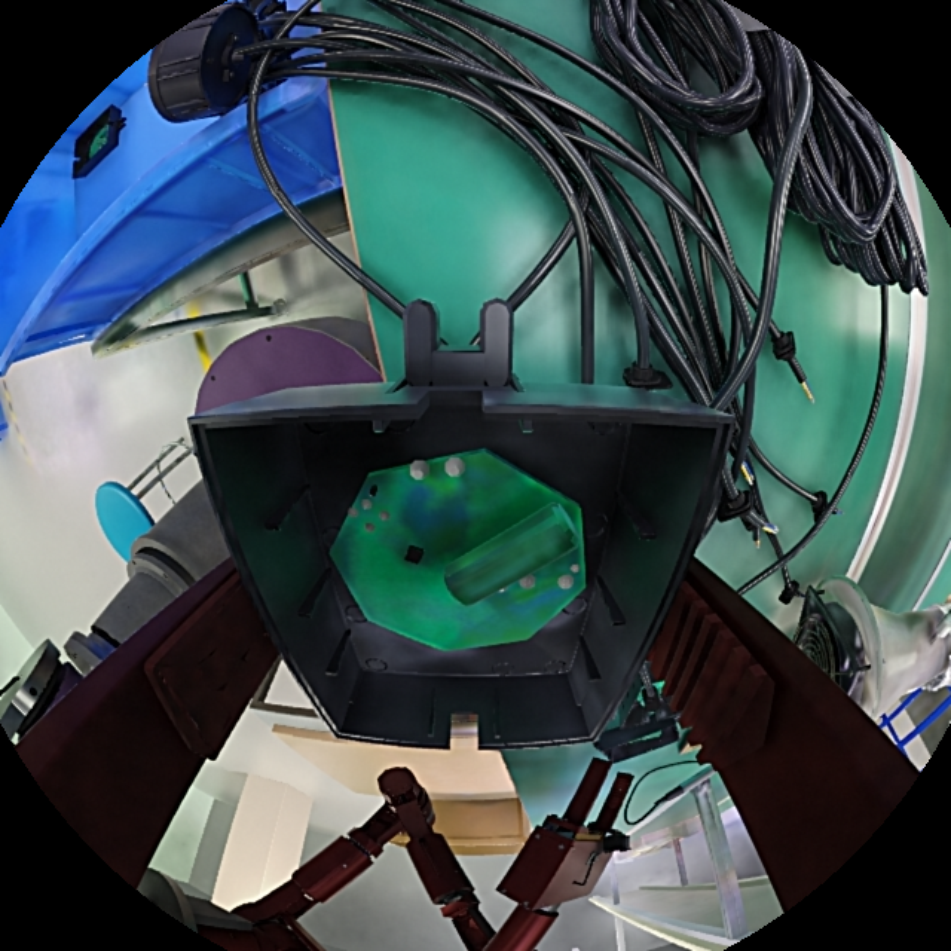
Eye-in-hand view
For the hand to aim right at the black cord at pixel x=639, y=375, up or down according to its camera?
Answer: up
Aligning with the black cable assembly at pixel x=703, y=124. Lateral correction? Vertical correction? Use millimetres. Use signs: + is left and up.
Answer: [-102, +166]
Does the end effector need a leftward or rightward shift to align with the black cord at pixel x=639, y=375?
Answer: right
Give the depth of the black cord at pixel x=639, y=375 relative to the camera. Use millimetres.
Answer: 145
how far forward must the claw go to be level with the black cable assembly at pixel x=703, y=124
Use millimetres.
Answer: 57
